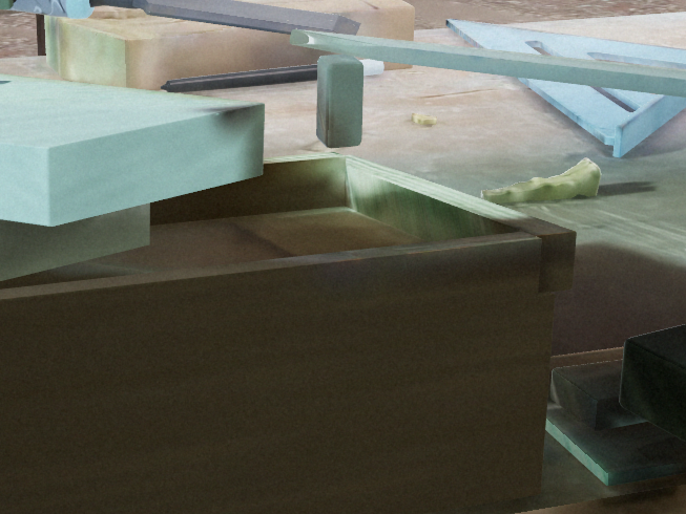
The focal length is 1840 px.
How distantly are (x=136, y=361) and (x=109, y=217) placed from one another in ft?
0.218

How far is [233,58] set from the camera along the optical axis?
1017 mm

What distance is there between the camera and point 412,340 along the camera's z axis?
1.848 feet

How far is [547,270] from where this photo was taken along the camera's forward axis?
576mm

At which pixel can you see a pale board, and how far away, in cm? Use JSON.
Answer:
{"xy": [6, 213], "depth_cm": 54.5}

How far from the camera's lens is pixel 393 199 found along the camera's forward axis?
68.3 cm

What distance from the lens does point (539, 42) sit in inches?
43.22

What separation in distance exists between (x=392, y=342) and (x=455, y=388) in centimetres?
2.9

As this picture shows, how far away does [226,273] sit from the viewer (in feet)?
1.754

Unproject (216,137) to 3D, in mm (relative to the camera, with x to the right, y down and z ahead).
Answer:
(-39, -37, 571)

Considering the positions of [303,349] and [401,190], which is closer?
[303,349]

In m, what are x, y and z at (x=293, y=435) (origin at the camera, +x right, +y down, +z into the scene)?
(-0.015, 0.055, 0.561)

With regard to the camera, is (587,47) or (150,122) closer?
(150,122)

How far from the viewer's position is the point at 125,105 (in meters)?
0.588

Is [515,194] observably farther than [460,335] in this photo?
Yes

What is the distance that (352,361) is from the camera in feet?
1.833

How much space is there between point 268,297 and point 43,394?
0.231ft

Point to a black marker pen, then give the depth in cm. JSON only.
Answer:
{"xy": [217, 80], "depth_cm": 100.5}

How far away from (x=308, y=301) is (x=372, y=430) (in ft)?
0.168
